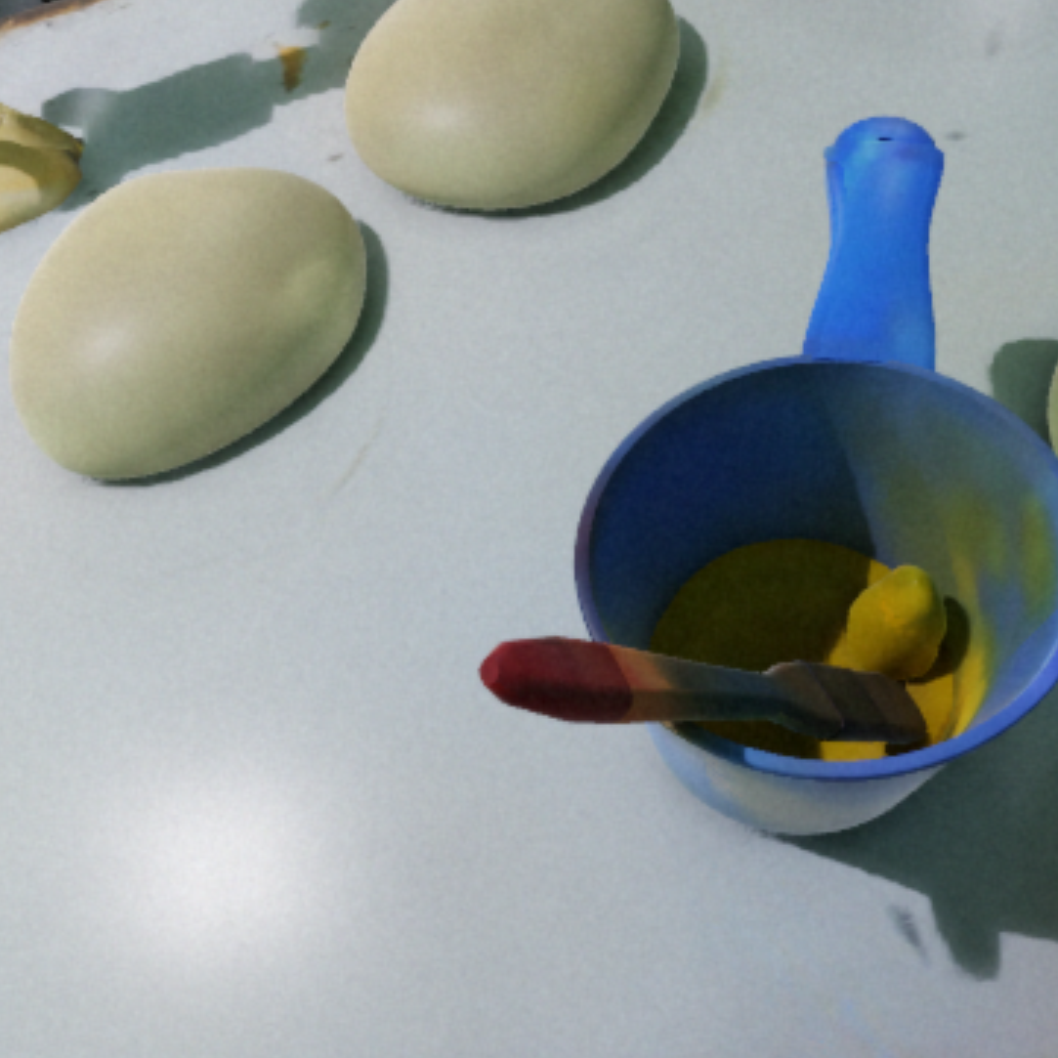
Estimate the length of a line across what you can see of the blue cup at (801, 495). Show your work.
Actual size ~ 14.2 cm
Endpoints: (574, 588), (1010, 411)
Apparent size = sqrt((1010 - 574)**2 + (588 - 411)**2) = 471 px
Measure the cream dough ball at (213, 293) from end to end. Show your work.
Actual size ~ 20.9 cm
Endpoints: (12, 395), (357, 222)
Apparent size = sqrt((357 - 12)**2 + (395 - 222)**2) = 386 px
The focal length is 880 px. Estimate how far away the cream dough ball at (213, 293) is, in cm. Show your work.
Distance = focal length * actual size / apparent size = 880 * 20.9 / 386 = 47.6 cm
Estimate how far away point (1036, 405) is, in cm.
40.8
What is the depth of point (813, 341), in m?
0.29
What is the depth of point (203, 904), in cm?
37.0
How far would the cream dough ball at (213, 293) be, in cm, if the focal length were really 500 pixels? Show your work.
Distance = focal length * actual size / apparent size = 500 * 20.9 / 386 = 27.1 cm
